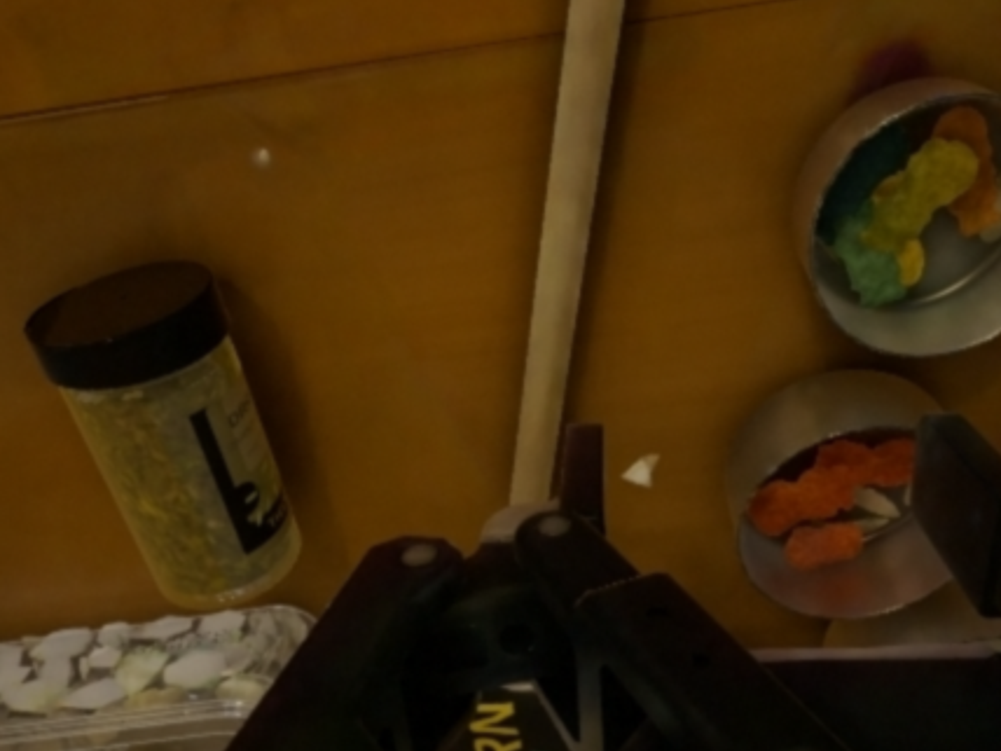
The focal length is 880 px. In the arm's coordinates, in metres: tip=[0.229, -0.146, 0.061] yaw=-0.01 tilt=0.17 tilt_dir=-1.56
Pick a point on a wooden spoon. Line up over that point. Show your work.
Wooden spoon: pixel (583, 118)
Spot straight below the gripper: (704, 279)
Offset right in the image ≈ -0.030 m
Offset up in the image ≈ 0.048 m
Image right, in the arm's axes = (cos(yaw), sin(yaw)) = (cos(-0.01), sin(-0.01)) = (1.000, -0.010)
Image up, in the arm's axes = (-sin(yaw), cos(yaw)) = (0.010, 1.000)
Move = offset right * image right + offset up * image up = -0.030 * (1.000, -0.010) + 0.048 * (0.010, 1.000) = (-0.030, 0.048) m
New position = tip + move = (0.229, -0.146) + (-0.030, 0.048) = (0.199, -0.098) m
Length of the move = sqrt((-0.030)^2 + 0.048^2) = 0.057 m
Lined up to begin with (within 0.02 m)? 0.057 >= 0.02, so no
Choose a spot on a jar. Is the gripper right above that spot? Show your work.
Jar: pixel (157, 445)
Spot straight below the gripper: (704, 279)
Offset right in the image ≈ -0.139 m
Offset up in the image ≈ -0.019 m
Image right, in the arm's axes = (cos(yaw), sin(yaw)) = (cos(-0.01), sin(-0.01)) = (1.000, -0.010)
Image up, in the arm's axes = (-sin(yaw), cos(yaw)) = (0.010, 1.000)
Move = offset right * image right + offset up * image up = -0.139 * (1.000, -0.010) + (-0.019) * (0.010, 1.000) = (-0.139, -0.018) m
New position = tip + move = (0.229, -0.146) + (-0.139, -0.018) = (0.090, -0.164) m
Length of the move = sqrt((-0.139)^2 + (-0.018)^2) = 0.140 m
Lined up (within 0.02 m)? 0.140 >= 0.02, so no
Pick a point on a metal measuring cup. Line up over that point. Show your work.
Metal measuring cup: pixel (962, 120)
Spot straight below the gripper: (704, 279)
Offset right in the image ≈ 0.060 m
Offset up in the image ≈ 0.042 m
Image right, in the arm's axes = (cos(yaw), sin(yaw)) = (cos(-0.01), sin(-0.01)) = (1.000, -0.010)
Image up, in the arm's axes = (-sin(yaw), cos(yaw)) = (0.010, 1.000)
Move = offset right * image right + offset up * image up = 0.060 * (1.000, -0.010) + 0.042 * (0.010, 1.000) = (0.060, 0.041) m
New position = tip + move = (0.229, -0.146) + (0.060, 0.041) = (0.289, -0.105) m
Length of the move = sqrt(0.060^2 + 0.041^2) = 0.073 m
Lined up to begin with (within 0.02 m)? 0.073 >= 0.02, so no
